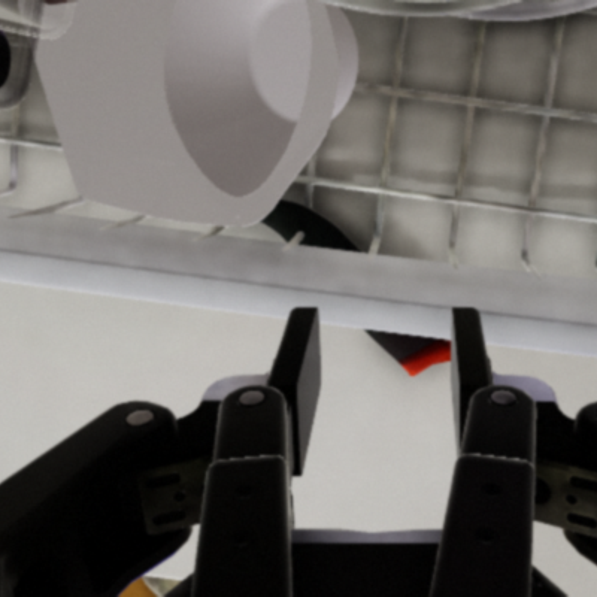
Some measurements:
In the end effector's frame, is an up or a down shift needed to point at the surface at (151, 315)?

down

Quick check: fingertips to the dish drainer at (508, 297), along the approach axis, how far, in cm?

6.6 cm

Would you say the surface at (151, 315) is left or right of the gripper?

left

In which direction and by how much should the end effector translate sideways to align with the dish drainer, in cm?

4.0 cm to the right

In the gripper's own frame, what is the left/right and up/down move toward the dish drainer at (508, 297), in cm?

4.0 cm to the right, 1.8 cm down

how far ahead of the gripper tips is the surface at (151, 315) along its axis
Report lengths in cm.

16.6 cm

